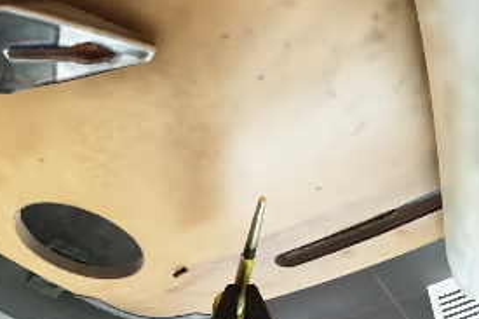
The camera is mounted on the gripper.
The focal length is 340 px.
Input: If the end effector travels 30 mm straight along where it's pointed, does it stop short of the pink handled pliers? Write 1 for yes and 0 for no.
Output: 0
Input: You're trying to reach the pink handled pliers. Move left or right?
Output: Left, that's it.
